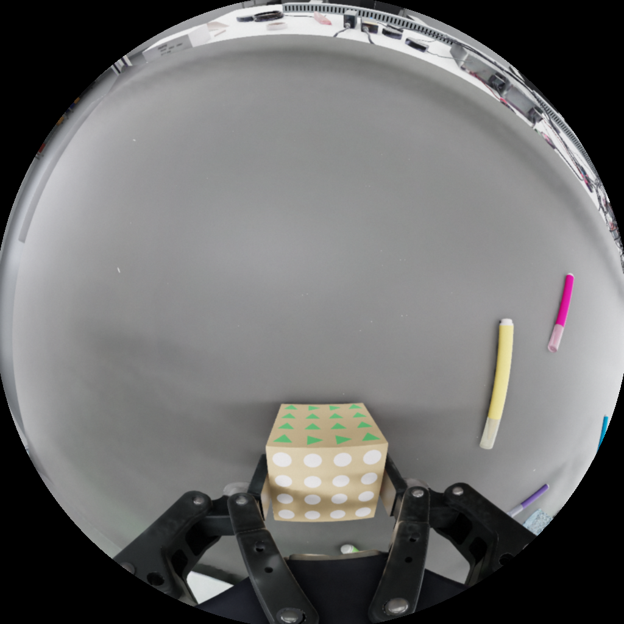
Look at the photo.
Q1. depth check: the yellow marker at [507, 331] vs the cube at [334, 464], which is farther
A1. yellow marker

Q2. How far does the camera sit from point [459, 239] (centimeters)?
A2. 16.1

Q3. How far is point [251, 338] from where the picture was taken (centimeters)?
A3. 15.7

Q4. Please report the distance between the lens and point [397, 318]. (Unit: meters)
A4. 0.158

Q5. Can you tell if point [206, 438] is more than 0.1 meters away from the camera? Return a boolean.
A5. true

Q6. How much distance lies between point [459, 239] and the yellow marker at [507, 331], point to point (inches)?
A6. 3.8

